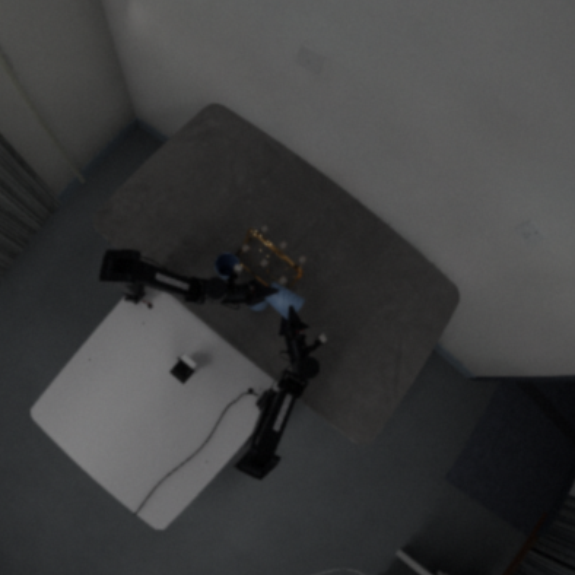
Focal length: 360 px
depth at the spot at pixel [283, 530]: 1.83 metres
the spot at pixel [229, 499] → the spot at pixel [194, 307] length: 1.28 metres
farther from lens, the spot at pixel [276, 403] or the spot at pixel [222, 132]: the spot at pixel [222, 132]
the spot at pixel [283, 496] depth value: 1.87 metres
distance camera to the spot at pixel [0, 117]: 1.10 metres
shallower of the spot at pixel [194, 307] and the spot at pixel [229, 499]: the spot at pixel [194, 307]
